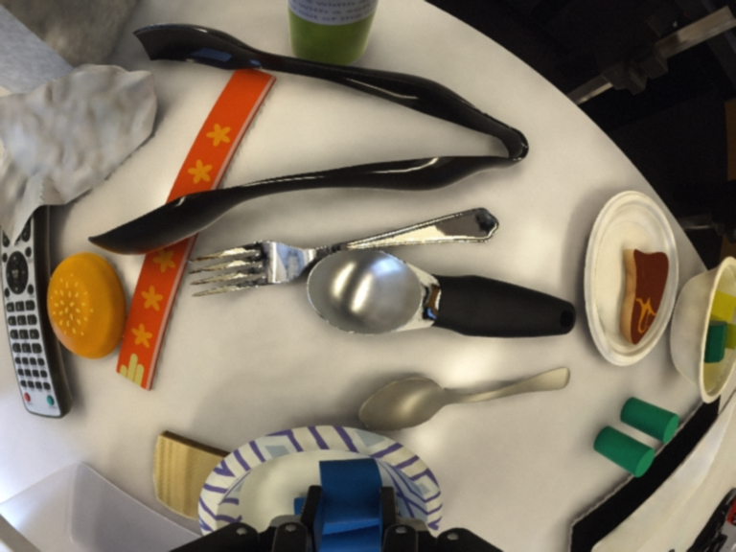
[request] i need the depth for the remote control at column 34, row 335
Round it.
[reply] 14 centimeters, roughly.
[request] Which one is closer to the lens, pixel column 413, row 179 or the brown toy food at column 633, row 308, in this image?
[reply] The closer one is pixel column 413, row 179.
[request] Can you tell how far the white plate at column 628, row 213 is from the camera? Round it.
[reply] 21 centimeters from the camera.
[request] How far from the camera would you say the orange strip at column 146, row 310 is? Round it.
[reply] Depth: 17 centimeters.
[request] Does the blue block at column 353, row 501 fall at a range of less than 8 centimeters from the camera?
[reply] no
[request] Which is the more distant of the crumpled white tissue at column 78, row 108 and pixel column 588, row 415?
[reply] I think pixel column 588, row 415.
